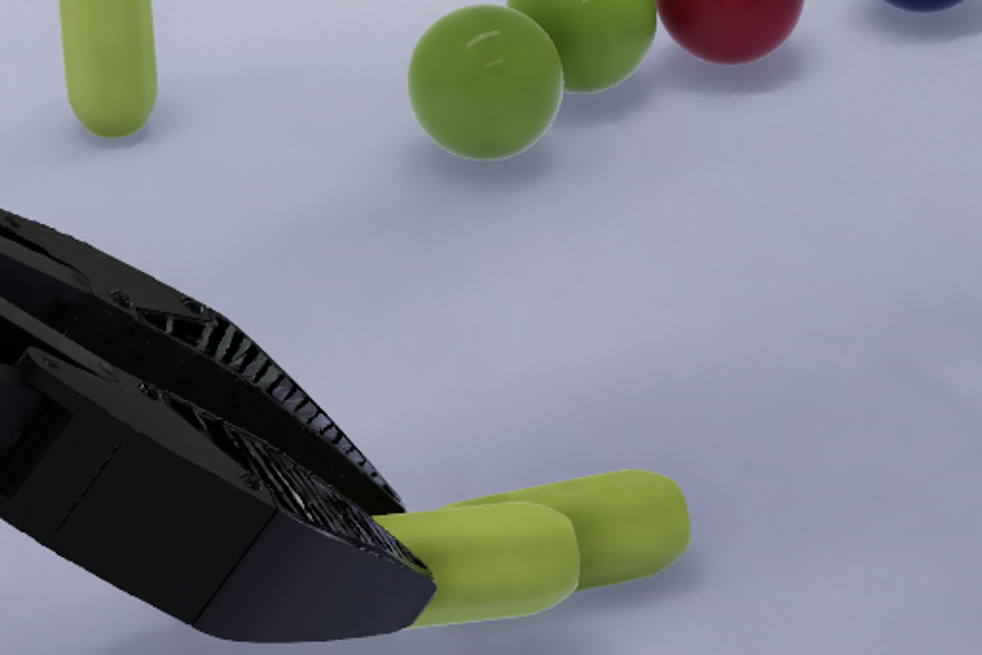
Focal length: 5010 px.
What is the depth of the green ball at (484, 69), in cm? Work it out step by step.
Actual span ≈ 3.4 cm
Edges: (484, 3), (484, 160)
Span in pixels = 160 - 3 = 157 px
Distance = focal length * actual span / span in pixels = 5010 * 3.4 / 157 = 108.5 cm
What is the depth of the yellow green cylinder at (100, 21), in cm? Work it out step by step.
Actual span ≈ 2.1 cm
Edges: (59, 25), (152, 17)
Span in pixels = sqrt((152 - 59)^2 + (25 - 17)^2) = 93 px
Distance = focal length * actual span / span in pixels = 5010 * 2.1 / 93 = 113.1 cm
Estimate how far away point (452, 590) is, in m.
0.907
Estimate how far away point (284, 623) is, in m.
0.875
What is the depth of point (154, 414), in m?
0.861
